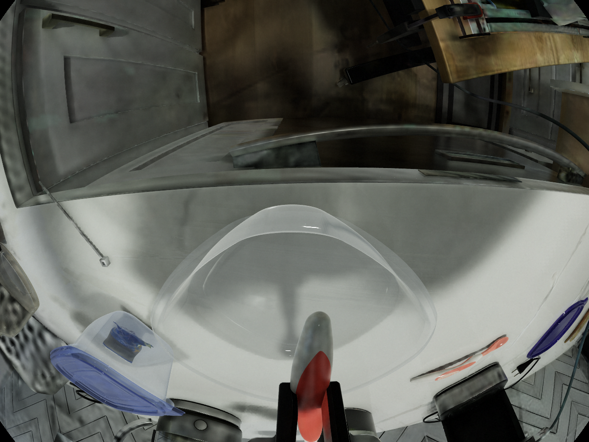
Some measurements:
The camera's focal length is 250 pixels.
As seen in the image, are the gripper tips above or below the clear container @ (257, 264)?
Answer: The gripper tips appear below the clear container @ (257, 264) in the image.
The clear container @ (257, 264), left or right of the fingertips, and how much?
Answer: Estimate: 3.1 centimeters to the left.
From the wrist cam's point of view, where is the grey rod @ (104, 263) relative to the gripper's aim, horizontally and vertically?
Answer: Move 16.7 centimeters to the left and 1.9 centimeters up.
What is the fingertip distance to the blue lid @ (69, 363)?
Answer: That's about 23.6 centimeters.
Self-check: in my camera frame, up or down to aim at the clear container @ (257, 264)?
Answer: That's a move up.
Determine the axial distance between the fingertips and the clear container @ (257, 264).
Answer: Approximately 8.1 centimeters.
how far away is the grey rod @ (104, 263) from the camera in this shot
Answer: The depth is 16.2 centimeters.
